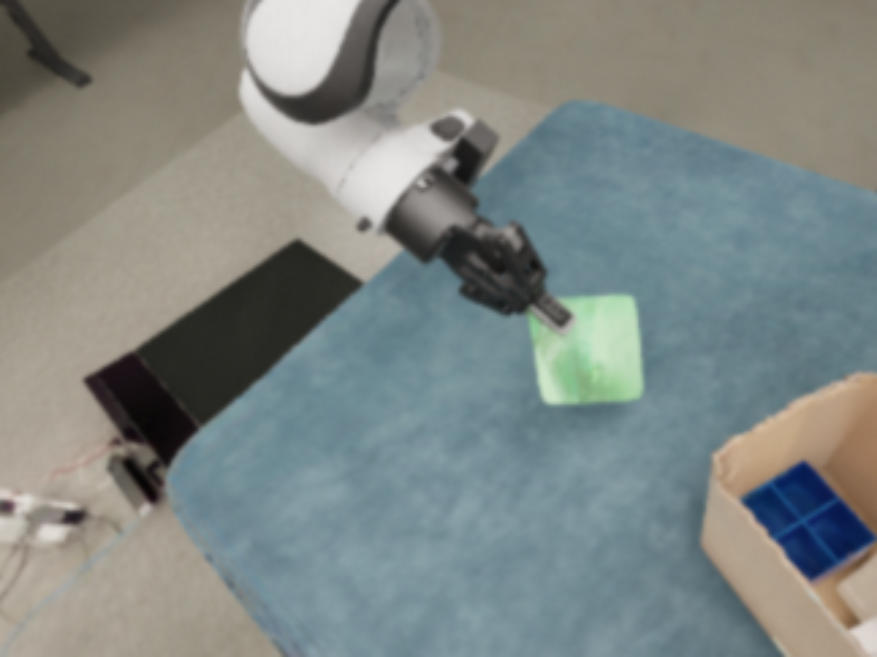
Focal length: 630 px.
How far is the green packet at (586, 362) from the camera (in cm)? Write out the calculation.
True size ≈ 8.8 cm
Edges: (581, 296), (589, 401)
Size in pixels = √((589 - 581)² + (401 - 296)²) = 105 px
Depth = focal length × true size / size in pixels = 630 × 8.8 / 105 = 52.8 cm
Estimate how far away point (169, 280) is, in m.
1.966
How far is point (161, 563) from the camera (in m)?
1.377
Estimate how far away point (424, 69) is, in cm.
51.1
